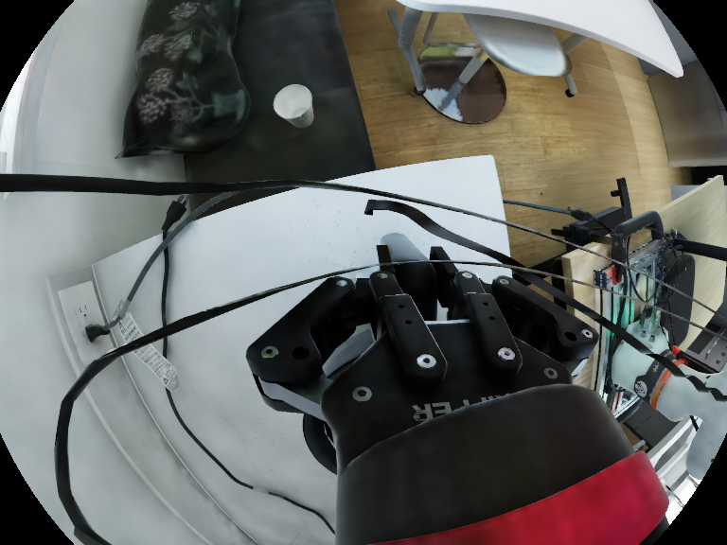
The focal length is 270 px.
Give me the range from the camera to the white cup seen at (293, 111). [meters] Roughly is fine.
I'd estimate 0.61 m.

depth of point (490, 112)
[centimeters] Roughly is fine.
108 cm.

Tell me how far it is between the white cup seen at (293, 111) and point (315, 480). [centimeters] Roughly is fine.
The distance is about 82 cm.

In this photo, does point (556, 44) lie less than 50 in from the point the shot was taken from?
Yep.

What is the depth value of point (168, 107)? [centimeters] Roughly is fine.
Point (168, 107) sits about 40 cm away.

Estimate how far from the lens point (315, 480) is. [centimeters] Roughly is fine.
The depth is 38 cm.

